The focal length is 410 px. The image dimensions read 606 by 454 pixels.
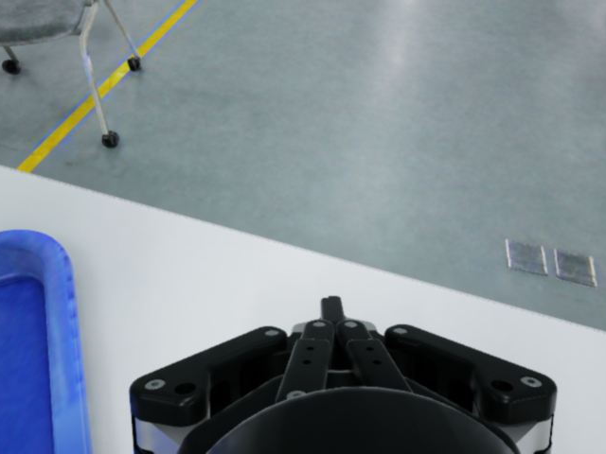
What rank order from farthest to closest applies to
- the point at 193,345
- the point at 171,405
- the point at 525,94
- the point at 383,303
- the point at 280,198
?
1. the point at 525,94
2. the point at 280,198
3. the point at 383,303
4. the point at 193,345
5. the point at 171,405

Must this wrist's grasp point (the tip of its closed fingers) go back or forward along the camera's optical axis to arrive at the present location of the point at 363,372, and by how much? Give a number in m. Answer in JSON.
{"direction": "back", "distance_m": 0.090}

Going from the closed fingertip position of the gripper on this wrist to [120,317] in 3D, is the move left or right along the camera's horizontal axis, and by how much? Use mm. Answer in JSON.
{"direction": "left", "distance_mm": 150}

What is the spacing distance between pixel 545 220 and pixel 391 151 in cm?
56.4

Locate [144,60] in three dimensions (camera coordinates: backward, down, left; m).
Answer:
(-1.775, -0.713, 0.675)

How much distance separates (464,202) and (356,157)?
403 millimetres

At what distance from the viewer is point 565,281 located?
1.203m

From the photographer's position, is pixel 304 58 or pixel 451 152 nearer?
pixel 451 152

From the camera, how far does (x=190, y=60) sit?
1788mm

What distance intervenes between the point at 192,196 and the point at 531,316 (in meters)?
1.171

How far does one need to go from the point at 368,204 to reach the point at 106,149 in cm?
92.9

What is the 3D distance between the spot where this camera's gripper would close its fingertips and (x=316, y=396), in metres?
0.138

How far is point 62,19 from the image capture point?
1.213 metres

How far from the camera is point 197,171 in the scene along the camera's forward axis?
1.411 metres

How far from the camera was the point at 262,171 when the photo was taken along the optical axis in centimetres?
142.2

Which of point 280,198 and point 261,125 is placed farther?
point 261,125

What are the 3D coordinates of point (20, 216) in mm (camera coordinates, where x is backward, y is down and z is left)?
(-363, -9, 244)

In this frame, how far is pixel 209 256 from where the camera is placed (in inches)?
13.60

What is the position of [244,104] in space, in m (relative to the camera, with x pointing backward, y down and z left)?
(-1.628, -0.482, 0.228)

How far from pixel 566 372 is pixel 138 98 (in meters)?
1.680

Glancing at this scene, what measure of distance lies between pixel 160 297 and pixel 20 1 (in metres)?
1.418

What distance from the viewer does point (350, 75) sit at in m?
1.769

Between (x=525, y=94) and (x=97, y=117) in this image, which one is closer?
(x=97, y=117)

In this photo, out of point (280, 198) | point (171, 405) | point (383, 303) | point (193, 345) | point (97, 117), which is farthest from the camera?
point (97, 117)

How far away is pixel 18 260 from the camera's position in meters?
0.314

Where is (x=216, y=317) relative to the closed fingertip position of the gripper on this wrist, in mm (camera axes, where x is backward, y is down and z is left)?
(-106, 24, 79)

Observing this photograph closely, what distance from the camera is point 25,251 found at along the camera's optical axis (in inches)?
12.12
